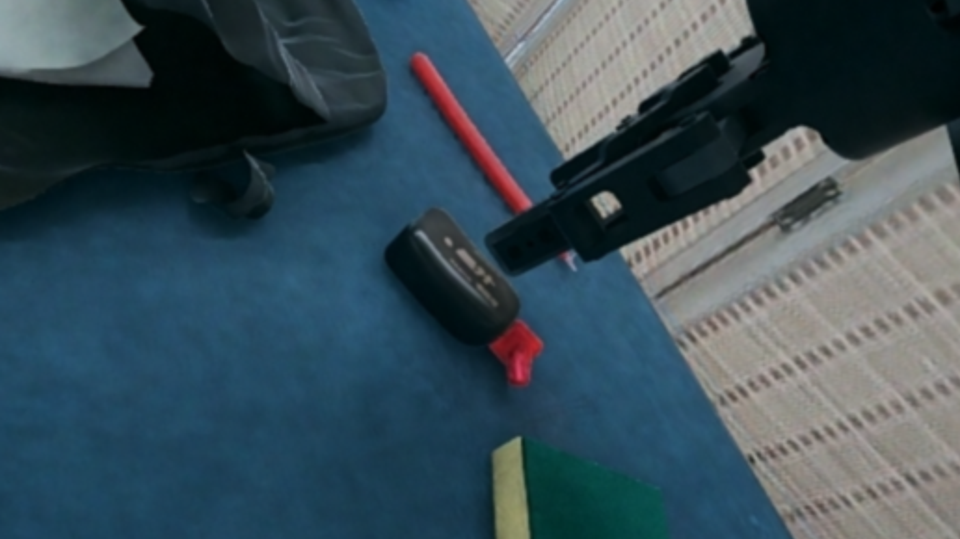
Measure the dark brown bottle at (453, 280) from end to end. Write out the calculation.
Real size: about 8.1 cm
Endpoints: (405, 227), (502, 335)
Size in pixels = sqrt((502 - 405)^2 + (335 - 227)^2) = 145 px
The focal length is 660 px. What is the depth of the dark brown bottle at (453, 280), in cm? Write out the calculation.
Distance from the camera = focal length * real size / size in pixels = 660 * 8.1 / 145 = 36.9 cm
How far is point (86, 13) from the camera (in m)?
0.34
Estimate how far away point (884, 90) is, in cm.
18.7
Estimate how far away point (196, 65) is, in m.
0.39
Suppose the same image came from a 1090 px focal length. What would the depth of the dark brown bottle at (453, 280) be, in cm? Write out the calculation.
Distance from the camera = focal length * real size / size in pixels = 1090 * 8.1 / 145 = 60.9 cm
